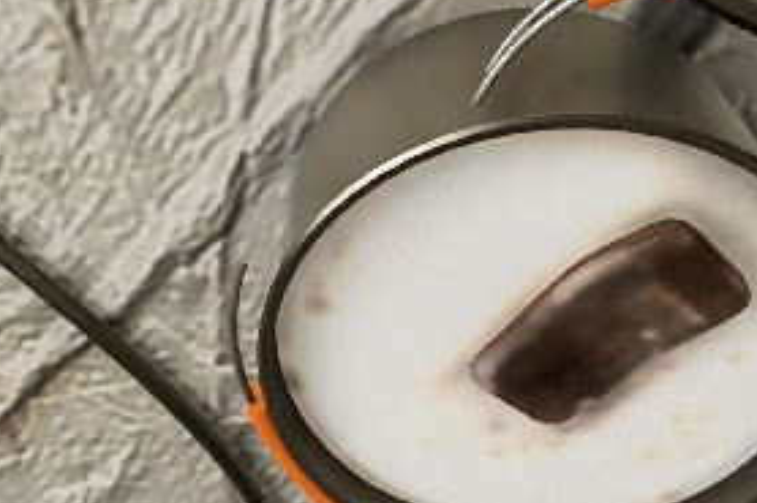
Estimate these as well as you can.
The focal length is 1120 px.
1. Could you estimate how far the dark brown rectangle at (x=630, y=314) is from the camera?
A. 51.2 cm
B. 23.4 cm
B
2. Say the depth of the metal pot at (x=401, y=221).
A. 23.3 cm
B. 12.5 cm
A
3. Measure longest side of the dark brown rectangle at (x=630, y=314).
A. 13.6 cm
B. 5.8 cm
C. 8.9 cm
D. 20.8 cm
B
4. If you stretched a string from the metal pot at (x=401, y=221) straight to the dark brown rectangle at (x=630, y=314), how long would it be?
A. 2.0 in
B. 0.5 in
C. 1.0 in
A
